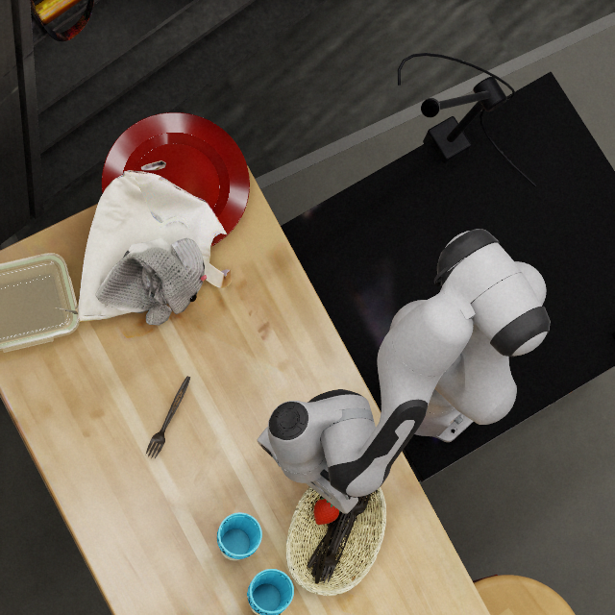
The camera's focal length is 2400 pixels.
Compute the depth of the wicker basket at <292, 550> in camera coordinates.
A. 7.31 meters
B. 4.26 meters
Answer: B
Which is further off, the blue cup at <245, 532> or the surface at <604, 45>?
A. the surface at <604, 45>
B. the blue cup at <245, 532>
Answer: A
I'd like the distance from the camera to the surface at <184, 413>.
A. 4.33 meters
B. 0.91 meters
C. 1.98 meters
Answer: A
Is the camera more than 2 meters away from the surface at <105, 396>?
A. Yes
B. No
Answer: A
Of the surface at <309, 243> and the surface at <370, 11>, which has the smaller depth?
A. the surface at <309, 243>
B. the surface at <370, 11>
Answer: A
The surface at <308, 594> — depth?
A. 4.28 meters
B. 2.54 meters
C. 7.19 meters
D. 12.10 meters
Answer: A
